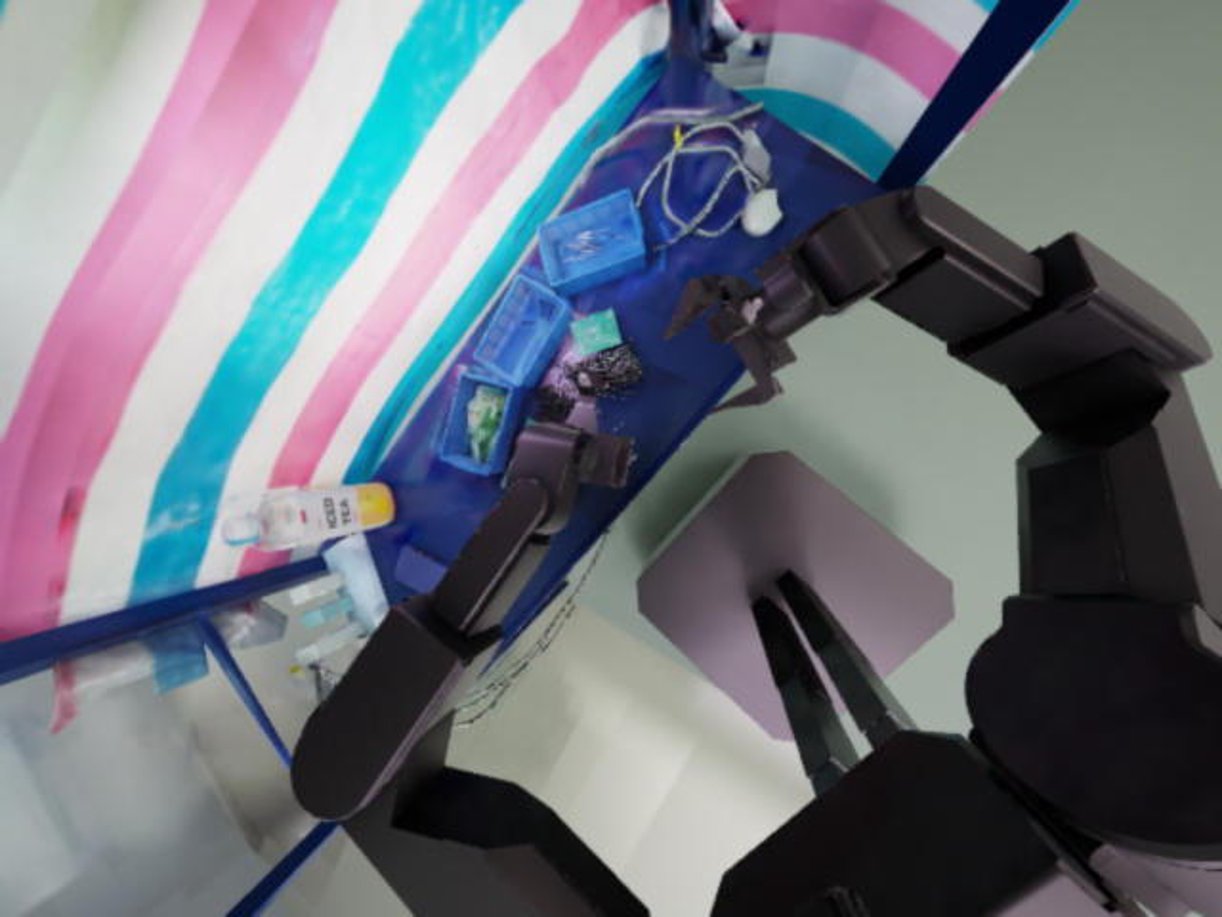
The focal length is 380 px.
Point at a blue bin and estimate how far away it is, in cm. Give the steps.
Pixel: (621, 264)
Edge pixels: (542, 265), (641, 226)
Span in the image = sqrt((641 - 542)^2 + (265 - 226)^2) = 106 px
Real span ≈ 14.8 cm
Distance from the camera = focal length * real span / span in the image = 380 * 14.8 / 106 = 53.1 cm
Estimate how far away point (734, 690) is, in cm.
103.4
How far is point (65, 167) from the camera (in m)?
0.297
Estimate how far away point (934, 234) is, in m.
0.308
